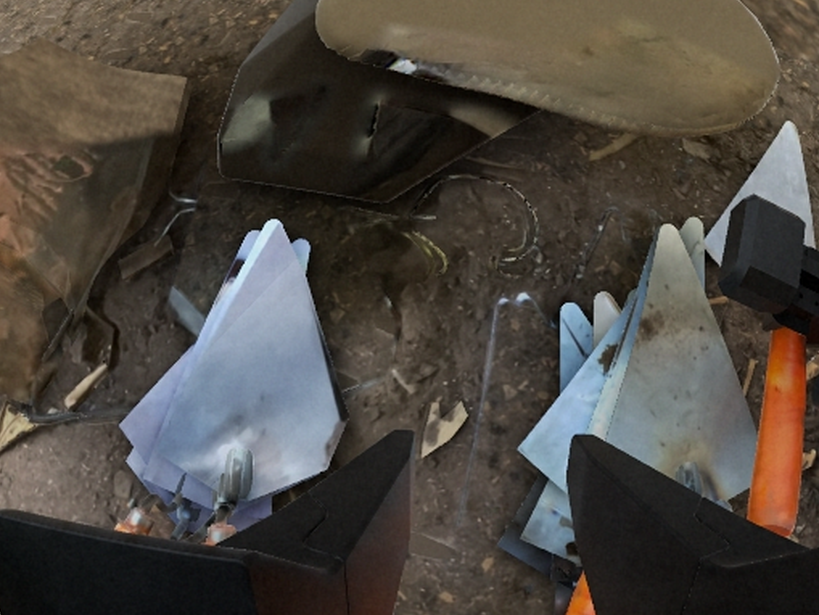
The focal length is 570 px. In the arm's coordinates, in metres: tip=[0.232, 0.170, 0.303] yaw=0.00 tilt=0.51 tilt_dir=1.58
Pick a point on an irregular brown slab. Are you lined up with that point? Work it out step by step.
Irregular brown slab: pixel (7, 182)
Going straight down, the gripper lands at: (456, 453)
Offset right in the image ≈ -0.340 m
Offset up in the image ≈ 0.169 m
Image right, in the arm's axes = (cos(yaw), sin(yaw)) = (cos(0.00), sin(0.00)) = (1.000, 0.000)
Image up, in the arm's axes = (-sin(yaw), cos(yaw)) = (0.000, 1.000)
Move = offset right × image right + offset up × image up = -0.340 × (1.000, 0.000) + 0.169 × (0.000, 1.000) = (-0.340, 0.169) m
Goal = tip + move = (0.232, 0.170) + (-0.340, 0.169) = (-0.108, 0.339) m
Length of the move = √((-0.340)² + 0.169²) = 0.380 m
Lined up (within 0.02 m)? 0.380 ≥ 0.02, so no
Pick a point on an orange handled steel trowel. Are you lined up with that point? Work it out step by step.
Orange handled steel trowel: pixel (769, 466)
Going straight down, the gripper lands at: (456, 453)
Offset right in the image ≈ 0.189 m
Offset up in the image ≈ -0.008 m
Image right, in the arm's axes = (cos(yaw), sin(yaw)) = (cos(0.00), sin(0.00)) = (1.000, 0.000)
Image up, in the arm's axes = (-sin(yaw), cos(yaw)) = (0.000, 1.000)
Move = offset right × image right + offset up × image up = 0.189 × (1.000, 0.000) + (-0.008) × (0.000, 1.000) = (0.189, -0.008) m
Goal = tip + move = (0.232, 0.170) + (0.189, -0.008) = (0.421, 0.162) m
Length of the move = √(0.189² + (-0.008)²) = 0.189 m
Lined up (within 0.02 m)? 0.189 ≥ 0.02, so no
